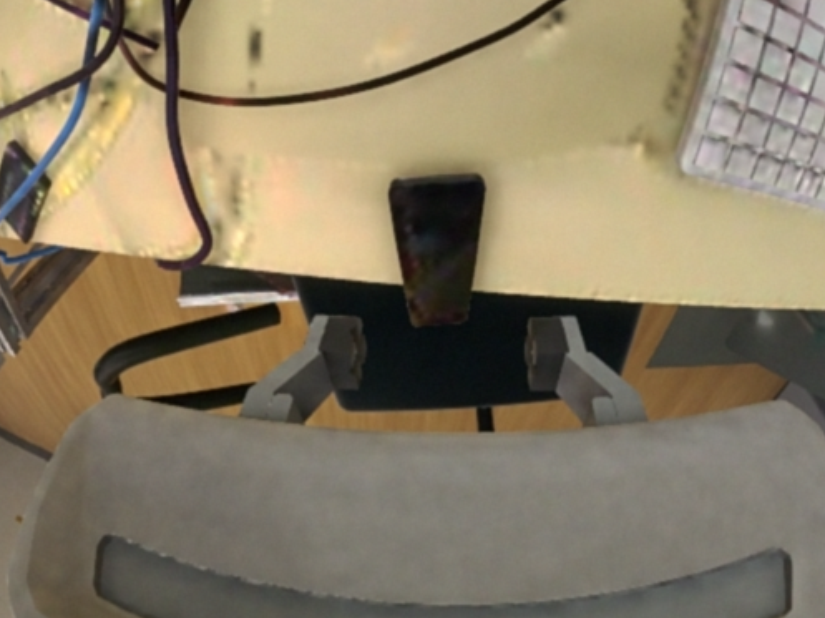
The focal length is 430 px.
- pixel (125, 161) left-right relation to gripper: Left.
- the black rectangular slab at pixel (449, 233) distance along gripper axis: 6.1 centimetres.
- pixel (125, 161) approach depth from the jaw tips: 6.6 centimetres.
